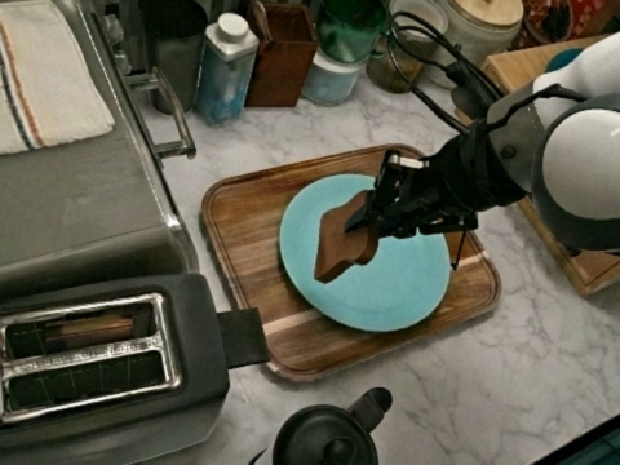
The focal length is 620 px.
**Compare the depth of the toast seen at (333, 248) and the blue bottle seen at (224, 75). Which is farther?**
the blue bottle

**Any idea how far the blue bottle seen at (224, 75) is from the toast seen at (333, 248)?**
341 mm

**Between the surface at (585, 159) and the surface at (216, 162), what's the distance?**
655 mm

